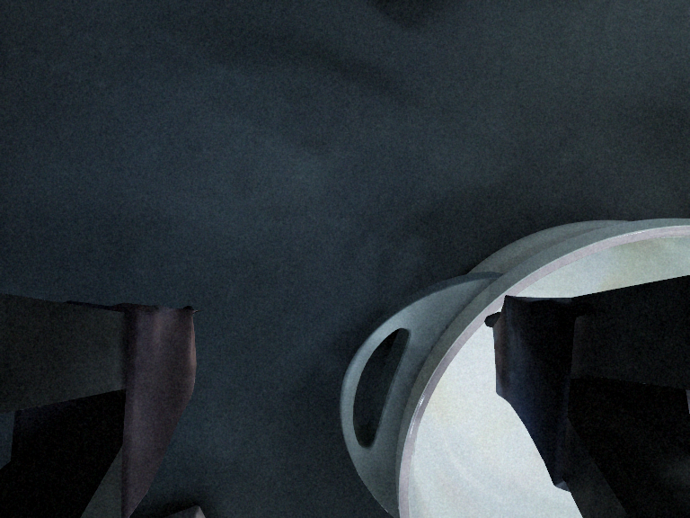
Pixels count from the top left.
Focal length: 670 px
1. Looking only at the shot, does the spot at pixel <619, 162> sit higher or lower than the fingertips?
higher
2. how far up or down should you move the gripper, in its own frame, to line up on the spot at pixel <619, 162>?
2 cm up
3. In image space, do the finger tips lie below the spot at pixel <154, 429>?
no
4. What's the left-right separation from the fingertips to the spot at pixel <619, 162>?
8 cm right
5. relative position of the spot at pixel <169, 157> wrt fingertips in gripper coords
5 cm left, 2 cm up and 9 cm forward
